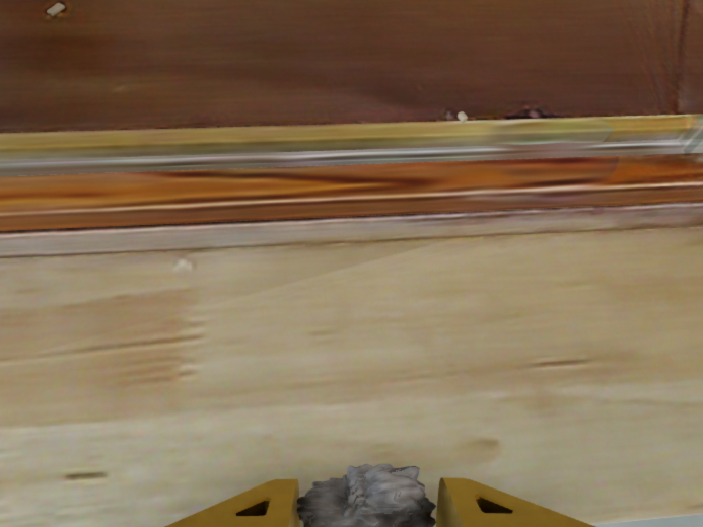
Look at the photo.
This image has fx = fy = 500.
Which has the lower depth value, the crumpled grey paper located at (374, 524) or pixel (365, 136)?
=> crumpled grey paper located at (374, 524)
Estimate the true distance between pixel (530, 428) and the crumpled grey paper located at (374, 524). (Unit: meters) Just the number.
=> 0.069
the camera and pixel (360, 430) more than 0.2 metres apart?
=> No
